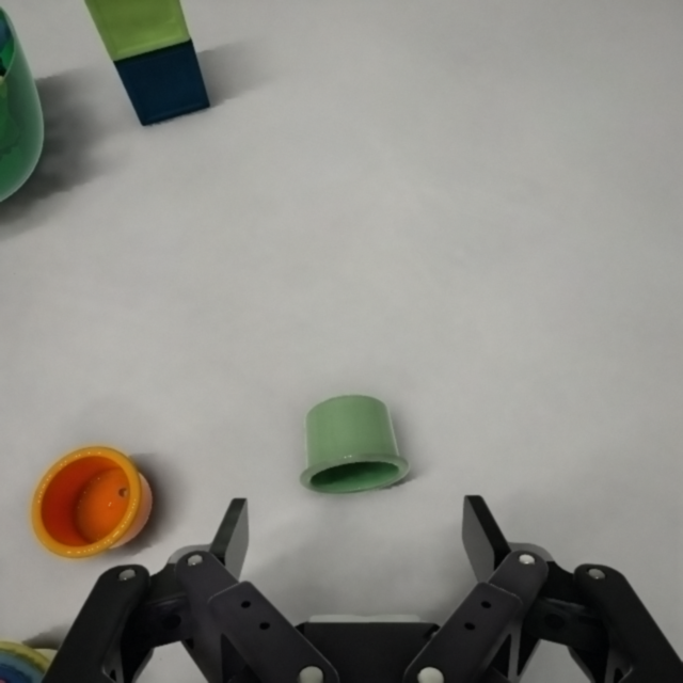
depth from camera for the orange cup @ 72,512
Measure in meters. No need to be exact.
0.26 meters.

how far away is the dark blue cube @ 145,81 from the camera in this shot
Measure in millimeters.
347 millimeters.

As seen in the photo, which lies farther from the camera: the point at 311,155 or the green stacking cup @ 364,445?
The point at 311,155.

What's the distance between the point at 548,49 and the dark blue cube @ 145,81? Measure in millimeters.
327 millimeters.

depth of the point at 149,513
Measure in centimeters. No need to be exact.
26 centimeters.

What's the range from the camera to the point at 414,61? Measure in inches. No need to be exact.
16 inches.

